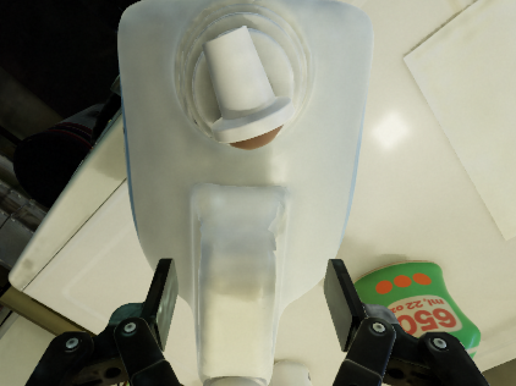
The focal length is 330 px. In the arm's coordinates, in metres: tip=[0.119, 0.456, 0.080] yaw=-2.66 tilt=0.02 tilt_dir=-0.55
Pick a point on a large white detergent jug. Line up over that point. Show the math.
Large white detergent jug: at (221, 169)
Where the gripper would land: (249, 238)
Error right in the image ≈ -0.016 m
Error up in the image ≈ 0.037 m
Image right, in the arm's axes = (cos(yaw), sin(yaw)) = (cos(-2.66), sin(-2.66)) = (-0.886, -0.463)
Image up, in the arm's axes = (-sin(yaw), cos(yaw)) = (0.463, -0.886)
Move = error right × image right + error up × image up = -0.016 × (-0.886, -0.463) + 0.037 × (0.463, -0.886) = (0.031, -0.025) m
Target = tip + move = (0.119, 0.456) + (0.031, -0.025) = (0.150, 0.431) m
Distance to move = √(0.031² + (-0.025)²) = 0.040 m
Lined up already (within 0.02 m)? 0.040 ≥ 0.02, so no
